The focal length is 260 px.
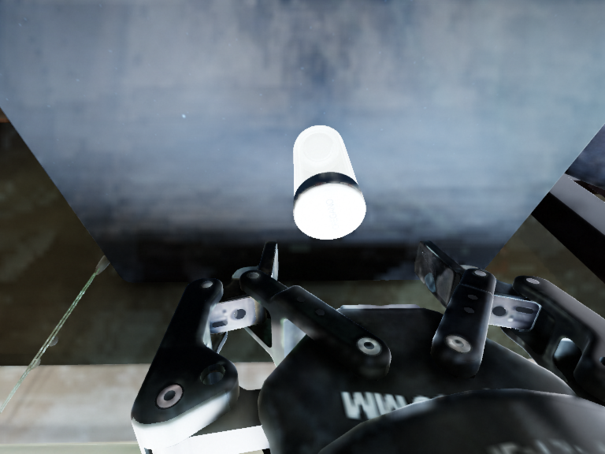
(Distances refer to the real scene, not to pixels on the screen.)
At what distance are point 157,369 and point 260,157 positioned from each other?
0.187m

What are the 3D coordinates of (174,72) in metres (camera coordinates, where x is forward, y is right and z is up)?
(0.182, -0.089, 0.107)

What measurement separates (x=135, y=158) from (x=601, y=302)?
584 mm

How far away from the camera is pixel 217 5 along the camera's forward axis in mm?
158

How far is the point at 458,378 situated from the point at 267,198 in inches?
8.43

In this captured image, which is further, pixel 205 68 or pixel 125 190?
pixel 125 190

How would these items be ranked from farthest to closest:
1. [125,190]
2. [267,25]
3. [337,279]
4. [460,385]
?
1. [337,279]
2. [125,190]
3. [267,25]
4. [460,385]

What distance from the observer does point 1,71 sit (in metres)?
0.178

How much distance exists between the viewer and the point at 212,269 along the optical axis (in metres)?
0.330

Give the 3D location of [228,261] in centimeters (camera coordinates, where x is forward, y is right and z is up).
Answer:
(32.0, -9.1, -4.2)

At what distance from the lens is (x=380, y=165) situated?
23.7 cm

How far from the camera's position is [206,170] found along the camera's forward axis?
0.769 feet

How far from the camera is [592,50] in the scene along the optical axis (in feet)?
0.594

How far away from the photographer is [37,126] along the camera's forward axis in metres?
0.203

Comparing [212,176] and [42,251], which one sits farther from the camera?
[42,251]

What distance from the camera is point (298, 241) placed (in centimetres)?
30.1

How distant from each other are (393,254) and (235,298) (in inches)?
10.09
